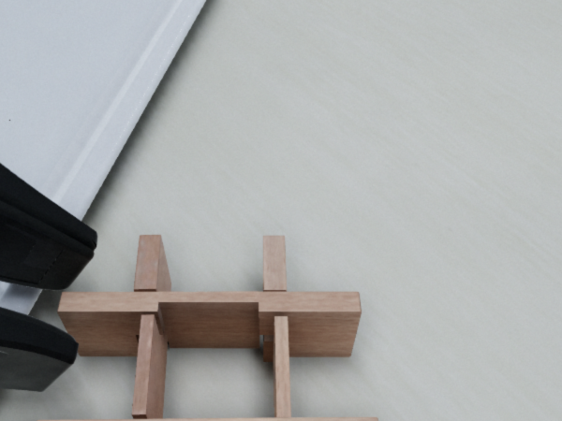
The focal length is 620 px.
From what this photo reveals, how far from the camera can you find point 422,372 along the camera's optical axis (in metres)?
0.17

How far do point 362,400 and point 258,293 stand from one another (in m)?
0.04

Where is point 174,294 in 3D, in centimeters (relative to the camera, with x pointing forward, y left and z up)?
(15.3, 2.6, -2.1)

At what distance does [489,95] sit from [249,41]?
0.319ft

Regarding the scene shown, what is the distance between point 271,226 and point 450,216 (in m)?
0.06

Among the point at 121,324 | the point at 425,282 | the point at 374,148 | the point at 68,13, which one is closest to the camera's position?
the point at 121,324

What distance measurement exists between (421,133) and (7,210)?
14.6cm

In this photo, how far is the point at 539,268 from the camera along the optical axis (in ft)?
0.63

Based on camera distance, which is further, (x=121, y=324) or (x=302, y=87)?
(x=302, y=87)

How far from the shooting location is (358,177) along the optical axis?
0.21 meters

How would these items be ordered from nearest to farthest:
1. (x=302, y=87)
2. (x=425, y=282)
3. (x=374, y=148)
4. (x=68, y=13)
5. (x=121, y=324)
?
(x=121, y=324)
(x=425, y=282)
(x=374, y=148)
(x=302, y=87)
(x=68, y=13)

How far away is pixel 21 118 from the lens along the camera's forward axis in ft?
0.73

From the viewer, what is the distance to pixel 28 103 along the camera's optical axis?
0.23 meters

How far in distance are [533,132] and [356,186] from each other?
0.07 metres

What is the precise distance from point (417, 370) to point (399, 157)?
79 mm

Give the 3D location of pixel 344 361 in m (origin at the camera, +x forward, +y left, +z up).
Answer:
(0.170, -0.017, -0.041)

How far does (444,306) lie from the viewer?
182 mm

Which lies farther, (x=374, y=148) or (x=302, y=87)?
(x=302, y=87)

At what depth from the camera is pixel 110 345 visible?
0.16 meters

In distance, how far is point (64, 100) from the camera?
229 mm

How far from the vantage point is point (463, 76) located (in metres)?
0.25

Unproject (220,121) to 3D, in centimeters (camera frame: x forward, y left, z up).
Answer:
(22.9, 2.2, 3.3)

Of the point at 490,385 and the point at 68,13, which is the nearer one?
the point at 490,385
